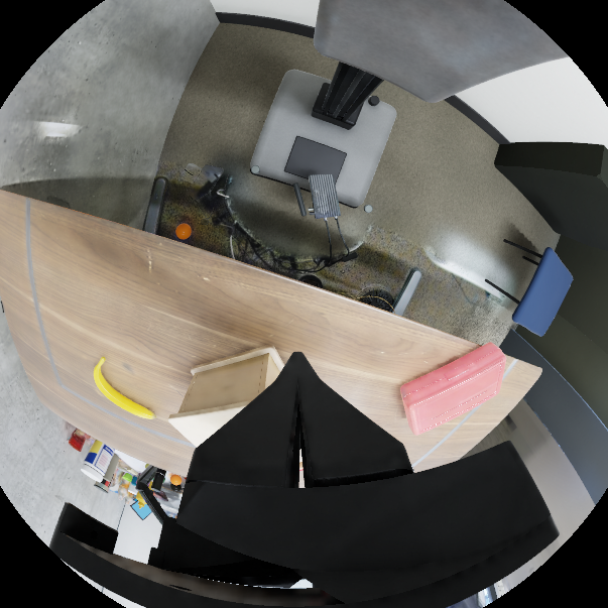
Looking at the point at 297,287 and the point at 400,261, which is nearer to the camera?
the point at 297,287

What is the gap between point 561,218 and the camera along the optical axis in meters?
0.859

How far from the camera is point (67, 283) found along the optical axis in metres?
0.287

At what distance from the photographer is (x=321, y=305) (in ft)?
1.055

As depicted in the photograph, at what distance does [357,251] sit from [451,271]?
594mm

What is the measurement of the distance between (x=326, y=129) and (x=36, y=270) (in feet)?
3.151

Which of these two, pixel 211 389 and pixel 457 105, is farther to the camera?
pixel 457 105

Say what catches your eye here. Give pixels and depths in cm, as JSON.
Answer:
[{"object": "white wipes canister", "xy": [98, 462], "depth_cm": 62.2}, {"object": "red-pink container", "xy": [424, 399], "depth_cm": 35.1}, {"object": "banana", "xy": [146, 414], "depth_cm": 40.4}]

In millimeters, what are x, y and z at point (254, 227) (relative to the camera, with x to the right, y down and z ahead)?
(-232, -359, 1105)

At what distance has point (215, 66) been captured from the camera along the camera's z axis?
2.338ft

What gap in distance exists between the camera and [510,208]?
105.6cm

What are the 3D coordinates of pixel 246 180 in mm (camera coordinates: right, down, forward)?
(-261, -556, 1002)

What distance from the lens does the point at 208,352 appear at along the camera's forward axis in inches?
13.85

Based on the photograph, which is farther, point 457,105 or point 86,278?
point 457,105

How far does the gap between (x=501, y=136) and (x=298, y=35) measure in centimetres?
115.2

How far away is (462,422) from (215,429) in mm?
587

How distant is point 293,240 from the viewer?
1142 mm

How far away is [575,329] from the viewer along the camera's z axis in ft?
3.011
